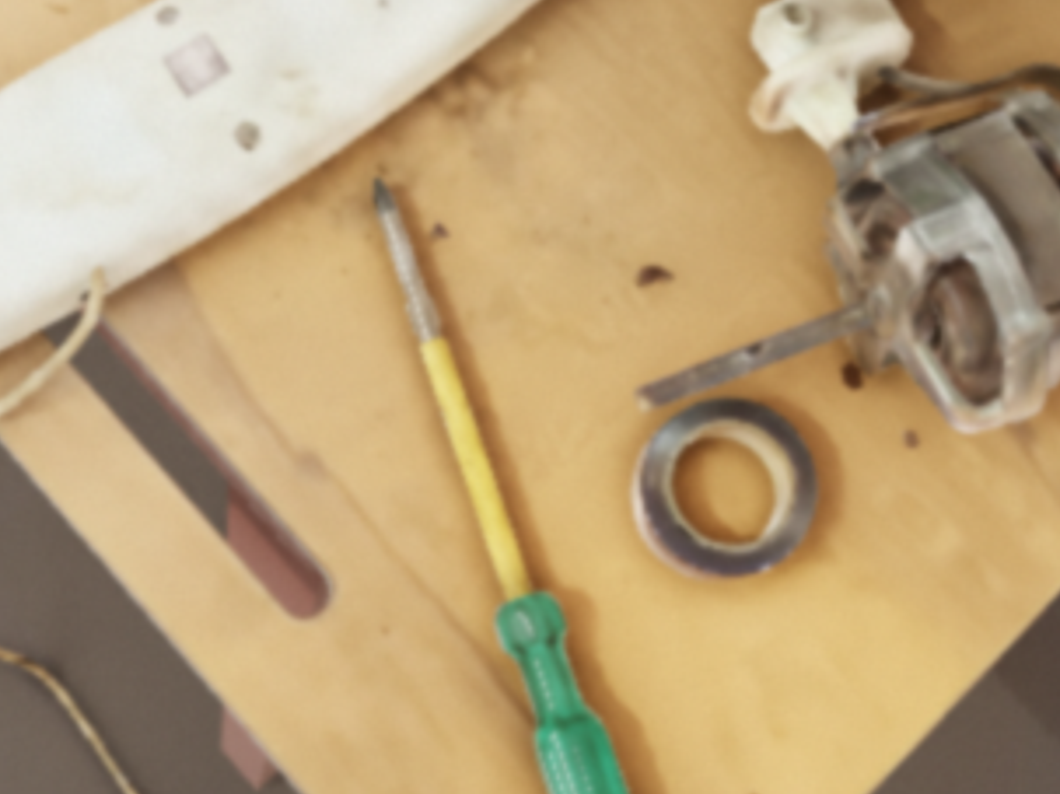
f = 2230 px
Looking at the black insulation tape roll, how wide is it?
0.060 metres
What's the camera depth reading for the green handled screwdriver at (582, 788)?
0.666 metres
